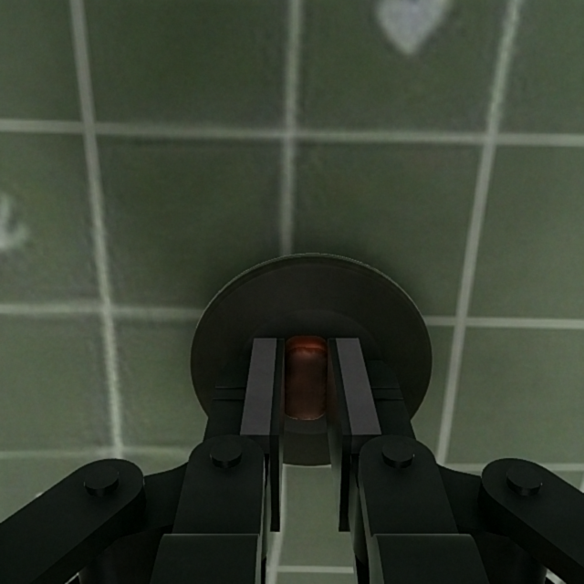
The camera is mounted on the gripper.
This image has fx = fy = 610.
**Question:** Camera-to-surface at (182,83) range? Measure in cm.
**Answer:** 14.3

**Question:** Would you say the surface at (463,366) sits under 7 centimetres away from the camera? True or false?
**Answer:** False.

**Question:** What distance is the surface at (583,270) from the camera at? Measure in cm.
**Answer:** 16.2

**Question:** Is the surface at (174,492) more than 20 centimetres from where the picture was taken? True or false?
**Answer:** False.

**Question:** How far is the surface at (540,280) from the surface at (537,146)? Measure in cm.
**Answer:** 3.6

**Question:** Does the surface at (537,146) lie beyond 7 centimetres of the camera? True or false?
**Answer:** True.

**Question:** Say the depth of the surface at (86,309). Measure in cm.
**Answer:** 16.7

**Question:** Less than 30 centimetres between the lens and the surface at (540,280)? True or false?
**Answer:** True.

